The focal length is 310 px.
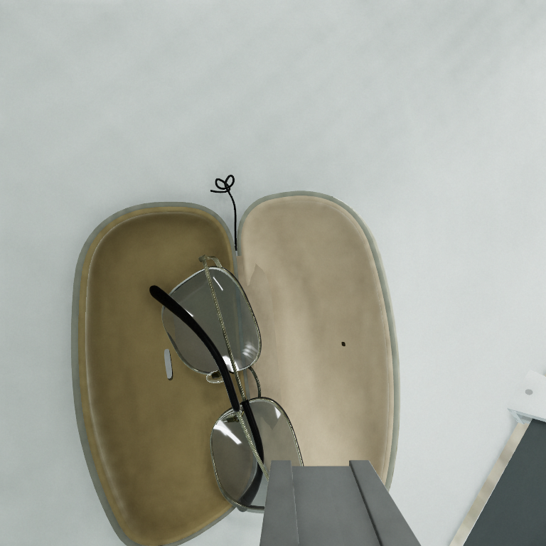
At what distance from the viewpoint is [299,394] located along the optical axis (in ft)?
0.620

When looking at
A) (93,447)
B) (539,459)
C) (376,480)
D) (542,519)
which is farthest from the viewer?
(539,459)

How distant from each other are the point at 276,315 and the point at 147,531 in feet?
0.396

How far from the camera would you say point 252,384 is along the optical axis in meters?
0.174

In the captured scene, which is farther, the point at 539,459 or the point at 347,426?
the point at 539,459

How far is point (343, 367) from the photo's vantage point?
17.6 cm

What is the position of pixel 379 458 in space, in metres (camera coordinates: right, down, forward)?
(0.053, 0.093, 0.153)

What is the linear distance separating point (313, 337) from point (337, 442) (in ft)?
0.199

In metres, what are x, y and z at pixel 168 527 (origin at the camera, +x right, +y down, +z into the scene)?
(-0.052, 0.128, 0.154)

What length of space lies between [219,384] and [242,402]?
0.040m

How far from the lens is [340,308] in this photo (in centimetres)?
17.1

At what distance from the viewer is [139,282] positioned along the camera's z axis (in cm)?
15.7

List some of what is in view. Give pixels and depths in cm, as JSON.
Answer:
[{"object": "thin metal framed glasses", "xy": [209, 308], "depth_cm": 16.5}]

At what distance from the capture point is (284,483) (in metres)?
0.064

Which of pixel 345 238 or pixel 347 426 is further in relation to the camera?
pixel 347 426

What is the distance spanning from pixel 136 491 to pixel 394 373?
141mm

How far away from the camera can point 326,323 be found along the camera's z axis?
0.590 feet

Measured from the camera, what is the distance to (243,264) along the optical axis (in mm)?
168
